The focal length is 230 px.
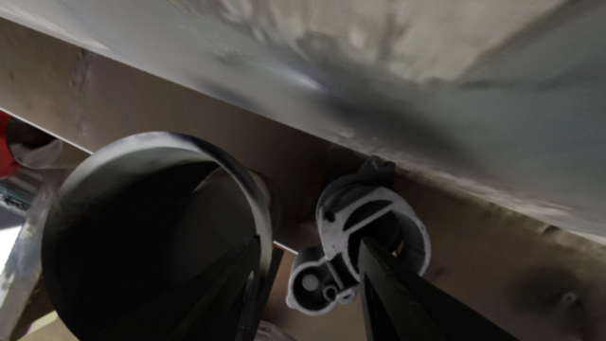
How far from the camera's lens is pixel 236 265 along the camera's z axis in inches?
2.66

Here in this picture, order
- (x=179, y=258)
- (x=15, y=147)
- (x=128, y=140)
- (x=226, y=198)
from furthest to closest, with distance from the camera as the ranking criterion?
(x=15, y=147), (x=226, y=198), (x=179, y=258), (x=128, y=140)

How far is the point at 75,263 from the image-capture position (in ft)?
0.40

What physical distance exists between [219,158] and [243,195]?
7.64 inches

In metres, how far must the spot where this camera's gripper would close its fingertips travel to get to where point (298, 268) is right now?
0.13

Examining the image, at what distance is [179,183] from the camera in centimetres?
20.4

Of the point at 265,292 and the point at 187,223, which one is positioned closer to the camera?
the point at 187,223

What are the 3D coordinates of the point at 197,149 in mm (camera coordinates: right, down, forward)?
(-54, -11, 114)

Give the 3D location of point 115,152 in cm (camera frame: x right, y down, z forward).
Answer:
(-9.6, -0.9, 11.5)

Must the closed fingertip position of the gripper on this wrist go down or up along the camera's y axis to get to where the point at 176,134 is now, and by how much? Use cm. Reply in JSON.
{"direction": "up", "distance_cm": 5.2}

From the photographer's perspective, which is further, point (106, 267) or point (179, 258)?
point (179, 258)

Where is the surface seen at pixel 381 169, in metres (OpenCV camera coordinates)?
(0.091, -0.002, 0.262)

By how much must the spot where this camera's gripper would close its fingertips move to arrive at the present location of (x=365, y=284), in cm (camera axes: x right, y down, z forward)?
(2.0, 0.9, -1.2)

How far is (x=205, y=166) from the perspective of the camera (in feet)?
0.67

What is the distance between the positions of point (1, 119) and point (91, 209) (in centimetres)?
98.0

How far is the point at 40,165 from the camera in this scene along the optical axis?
633 mm

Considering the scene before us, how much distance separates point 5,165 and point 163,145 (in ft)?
3.40

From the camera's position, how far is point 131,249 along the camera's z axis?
160mm

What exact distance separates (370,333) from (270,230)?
58 mm

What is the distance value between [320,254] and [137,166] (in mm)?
168

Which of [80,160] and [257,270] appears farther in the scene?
[80,160]

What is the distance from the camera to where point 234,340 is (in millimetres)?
73

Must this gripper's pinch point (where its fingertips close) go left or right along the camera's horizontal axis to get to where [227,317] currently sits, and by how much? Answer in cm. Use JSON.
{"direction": "left", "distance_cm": 2.8}

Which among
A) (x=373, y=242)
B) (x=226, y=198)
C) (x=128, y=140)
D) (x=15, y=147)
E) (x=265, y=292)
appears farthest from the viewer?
(x=15, y=147)

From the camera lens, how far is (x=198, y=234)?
0.25m

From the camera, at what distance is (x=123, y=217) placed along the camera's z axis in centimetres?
15.5
